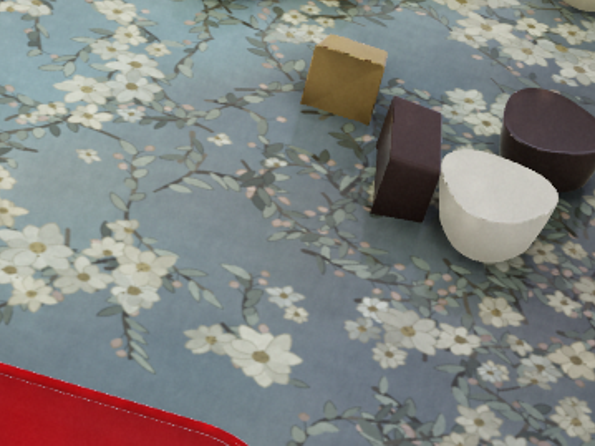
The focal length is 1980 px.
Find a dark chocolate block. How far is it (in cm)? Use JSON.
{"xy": [415, 141], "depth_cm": 55.0}
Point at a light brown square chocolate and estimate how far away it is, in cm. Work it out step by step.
Position in the image: (332, 73)
Edge pixels: (334, 114), (354, 41)
Span in the image = sqrt((354 - 334)**2 + (114 - 41)**2) = 76 px
Physical span ~ 2.2 cm
Depth = focal length * physical span / span in the image = 1980 * 2.2 / 76 = 57.3 cm
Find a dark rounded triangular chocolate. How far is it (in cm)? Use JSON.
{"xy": [561, 156], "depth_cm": 56.7}
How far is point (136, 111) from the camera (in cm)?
56.5
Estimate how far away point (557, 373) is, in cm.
51.0
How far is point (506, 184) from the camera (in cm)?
54.8
